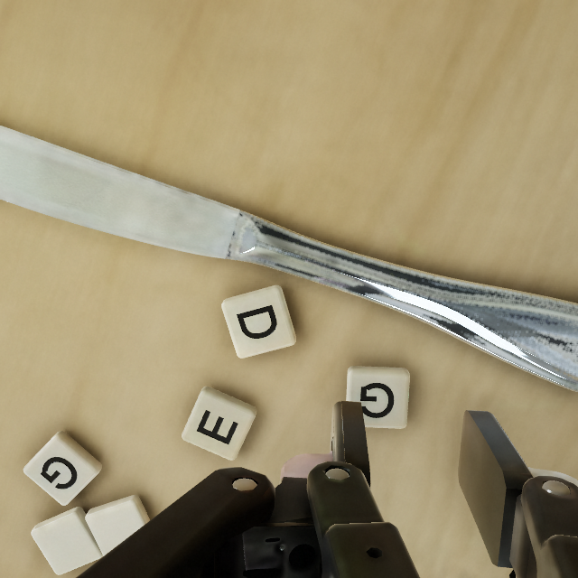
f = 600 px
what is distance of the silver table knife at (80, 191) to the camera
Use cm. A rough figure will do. about 18 cm
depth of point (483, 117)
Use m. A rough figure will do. about 0.17 m
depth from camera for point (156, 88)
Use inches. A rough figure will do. about 7 in
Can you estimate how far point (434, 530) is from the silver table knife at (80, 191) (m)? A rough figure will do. about 0.16 m
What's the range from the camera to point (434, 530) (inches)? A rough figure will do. about 8 in
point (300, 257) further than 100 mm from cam yes
